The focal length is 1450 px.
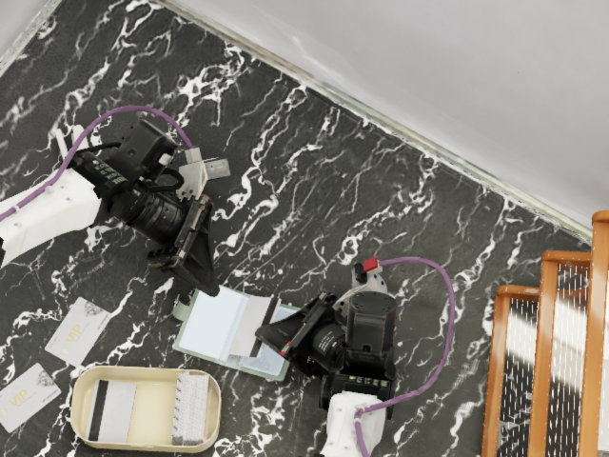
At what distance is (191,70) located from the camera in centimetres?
208.5

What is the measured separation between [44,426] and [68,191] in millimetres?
371

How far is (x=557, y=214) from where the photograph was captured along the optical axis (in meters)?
1.995

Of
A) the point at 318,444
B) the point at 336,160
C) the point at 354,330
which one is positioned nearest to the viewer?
the point at 354,330

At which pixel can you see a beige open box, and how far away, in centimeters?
(148, 395), 189.7 centimeters

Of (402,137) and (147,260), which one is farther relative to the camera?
(402,137)

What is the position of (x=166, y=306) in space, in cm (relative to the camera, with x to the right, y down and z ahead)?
(-18.4, 10.4, 194.7)

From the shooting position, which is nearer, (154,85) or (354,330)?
(354,330)

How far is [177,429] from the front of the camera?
1.830 m

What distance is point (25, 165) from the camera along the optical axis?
80.10 inches

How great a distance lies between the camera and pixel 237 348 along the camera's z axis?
1.897 metres

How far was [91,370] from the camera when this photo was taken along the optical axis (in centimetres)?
187.3

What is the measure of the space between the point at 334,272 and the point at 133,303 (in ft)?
0.895

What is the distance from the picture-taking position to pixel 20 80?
2087 mm

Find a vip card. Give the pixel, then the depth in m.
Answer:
[41,385], 1.908 m

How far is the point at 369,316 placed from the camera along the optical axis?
1.691 meters

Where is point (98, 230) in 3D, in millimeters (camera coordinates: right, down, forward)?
(-282, 3, 1992)

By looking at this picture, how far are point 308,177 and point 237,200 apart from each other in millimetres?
104

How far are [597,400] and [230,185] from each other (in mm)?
654
